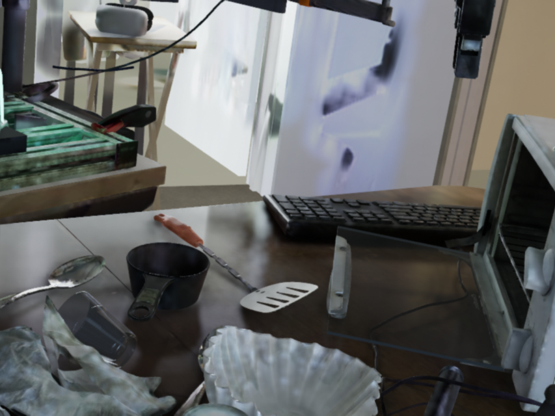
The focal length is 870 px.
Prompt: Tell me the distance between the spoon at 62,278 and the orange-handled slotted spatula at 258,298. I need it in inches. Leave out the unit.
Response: 7.8

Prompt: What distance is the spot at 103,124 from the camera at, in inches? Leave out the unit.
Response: 51.0

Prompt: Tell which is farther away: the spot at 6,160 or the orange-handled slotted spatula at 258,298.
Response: spot at 6,160

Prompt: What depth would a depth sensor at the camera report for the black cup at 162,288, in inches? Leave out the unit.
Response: 31.9

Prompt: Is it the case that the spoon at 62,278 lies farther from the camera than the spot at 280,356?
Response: Yes

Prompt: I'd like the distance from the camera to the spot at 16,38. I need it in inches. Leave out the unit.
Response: 55.2

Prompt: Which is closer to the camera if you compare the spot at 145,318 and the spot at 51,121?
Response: spot at 145,318

